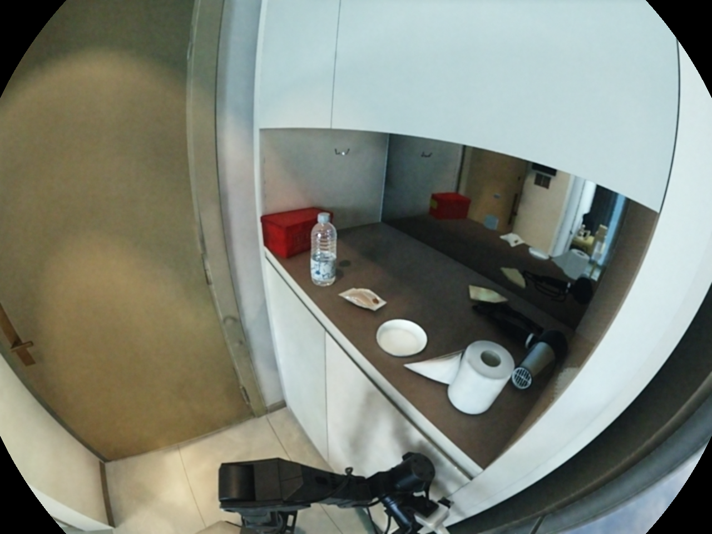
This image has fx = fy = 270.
I need to know which is nearer the camera, the white paper towel roll at (470, 394) or the wrapped bun at (363, 296). -> The white paper towel roll.
Work out how far the clear water bottle at (327, 257) is from the camera's viewpoint. I need it in cm. -> ~67.6 cm.
distance from camera to the paper dish at (408, 336) (cm)? -> ~56.9 cm.
How far is the spot at (85, 345) from me, looking through this camera (cm)? -> ~64.0 cm.
the depth at the spot at (225, 23) (cm)? -> ~52.7 cm.
